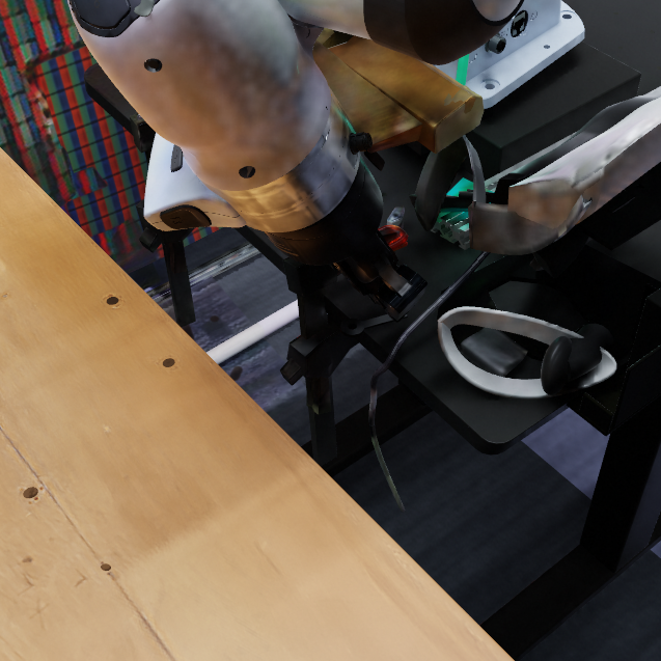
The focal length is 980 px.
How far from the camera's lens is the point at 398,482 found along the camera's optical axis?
5.449 ft

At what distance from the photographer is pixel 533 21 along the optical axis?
2.806ft

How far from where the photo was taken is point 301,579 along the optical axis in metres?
0.570

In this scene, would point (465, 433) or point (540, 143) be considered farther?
point (540, 143)

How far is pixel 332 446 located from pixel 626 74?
43.0 centimetres

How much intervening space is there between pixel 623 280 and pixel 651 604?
0.897 metres

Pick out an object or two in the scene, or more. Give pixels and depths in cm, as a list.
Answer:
- oval ring (593, 360): 66.6 cm

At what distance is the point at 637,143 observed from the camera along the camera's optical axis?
22.21 inches

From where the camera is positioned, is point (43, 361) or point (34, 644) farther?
point (43, 361)

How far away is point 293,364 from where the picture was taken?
0.804 metres

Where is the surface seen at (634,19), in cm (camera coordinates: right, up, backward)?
(32.4, 33.0, -104.8)

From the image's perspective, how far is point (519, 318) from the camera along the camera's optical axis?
2.195ft

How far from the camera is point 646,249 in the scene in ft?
2.594

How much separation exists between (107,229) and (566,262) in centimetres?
120.1

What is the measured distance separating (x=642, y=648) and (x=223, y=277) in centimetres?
109.0

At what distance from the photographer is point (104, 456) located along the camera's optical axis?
64.0cm

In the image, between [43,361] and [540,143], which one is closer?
[43,361]

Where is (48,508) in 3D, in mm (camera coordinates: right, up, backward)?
(-175, -111, -613)
